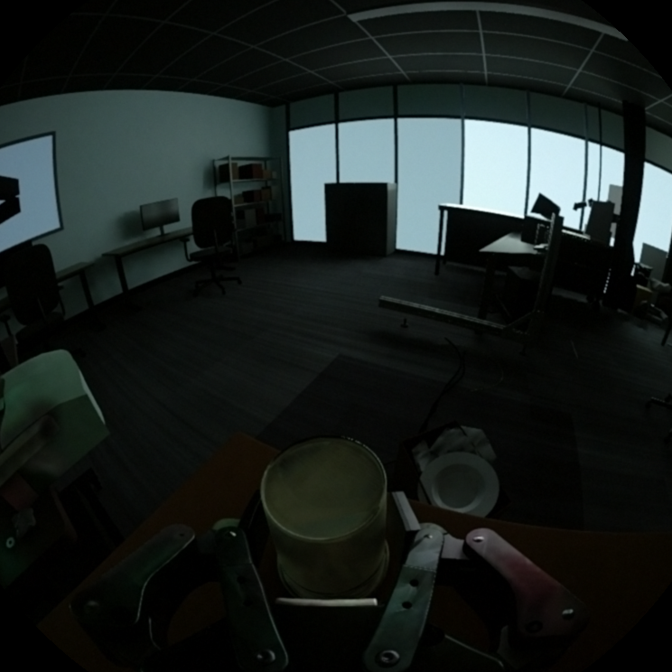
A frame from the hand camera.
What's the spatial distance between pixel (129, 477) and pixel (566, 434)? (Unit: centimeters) It comes to 228 cm.
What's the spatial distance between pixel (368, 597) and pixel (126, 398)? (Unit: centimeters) It comes to 198 cm.
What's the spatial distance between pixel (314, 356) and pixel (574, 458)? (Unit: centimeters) It comes to 173 cm.
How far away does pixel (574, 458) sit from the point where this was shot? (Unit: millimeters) The camera is 1016 mm from pixel (574, 458).
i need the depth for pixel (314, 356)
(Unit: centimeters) Pixel (314, 356) sits about 195 cm away.
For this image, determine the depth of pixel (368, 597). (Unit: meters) Roughly 0.12 m from the viewpoint.
